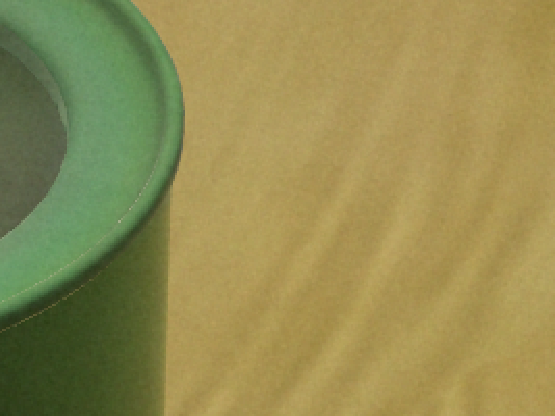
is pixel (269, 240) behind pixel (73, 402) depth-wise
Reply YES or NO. YES
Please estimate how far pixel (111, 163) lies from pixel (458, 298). approx. 22.1 centimeters
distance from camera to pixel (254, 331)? approx. 69.2 centimeters
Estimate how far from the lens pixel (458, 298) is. approx. 70.2 centimeters
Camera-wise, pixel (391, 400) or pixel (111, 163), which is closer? pixel (111, 163)
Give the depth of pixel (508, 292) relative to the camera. approx. 70.4 centimeters
